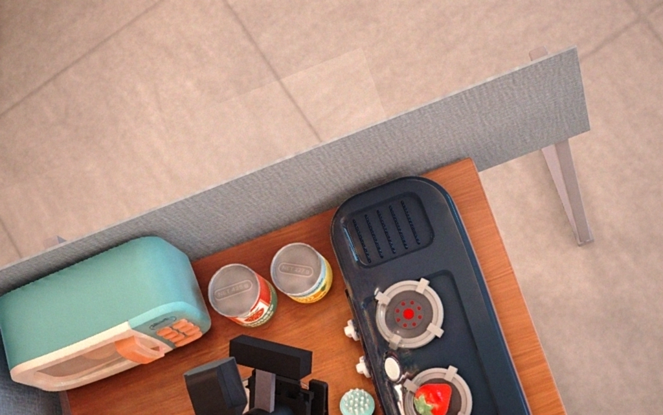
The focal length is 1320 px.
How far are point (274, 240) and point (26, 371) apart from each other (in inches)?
13.74

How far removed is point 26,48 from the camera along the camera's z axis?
2688mm

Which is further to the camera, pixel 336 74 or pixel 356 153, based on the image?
pixel 336 74

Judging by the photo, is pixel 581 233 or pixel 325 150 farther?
pixel 581 233

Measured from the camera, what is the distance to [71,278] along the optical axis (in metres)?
1.574

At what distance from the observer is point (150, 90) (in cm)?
259.6

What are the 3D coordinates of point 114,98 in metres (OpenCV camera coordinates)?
(-0.429, -0.215, 2.610)

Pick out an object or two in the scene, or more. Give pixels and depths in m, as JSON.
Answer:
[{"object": "red toy fruit", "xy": [439, 399], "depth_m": 1.501}, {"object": "tomato sauce can", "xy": [226, 296], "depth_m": 1.605}, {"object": "mint green brush", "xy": [351, 404], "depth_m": 1.585}, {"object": "teal toy microwave", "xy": [134, 308], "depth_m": 1.546}]

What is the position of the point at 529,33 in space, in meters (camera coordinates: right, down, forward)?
(0.367, -0.322, 2.438)

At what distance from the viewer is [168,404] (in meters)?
1.667

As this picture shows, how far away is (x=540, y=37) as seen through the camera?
2.431 metres

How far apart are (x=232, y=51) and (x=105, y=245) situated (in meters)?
1.061

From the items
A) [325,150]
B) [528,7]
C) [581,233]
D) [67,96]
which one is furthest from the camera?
[67,96]

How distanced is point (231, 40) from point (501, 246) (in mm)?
1112

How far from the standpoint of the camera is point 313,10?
2555 mm

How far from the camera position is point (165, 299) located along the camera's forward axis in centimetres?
154.5

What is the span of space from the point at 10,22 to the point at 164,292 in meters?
1.342

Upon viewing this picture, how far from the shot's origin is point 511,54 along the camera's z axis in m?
2.436
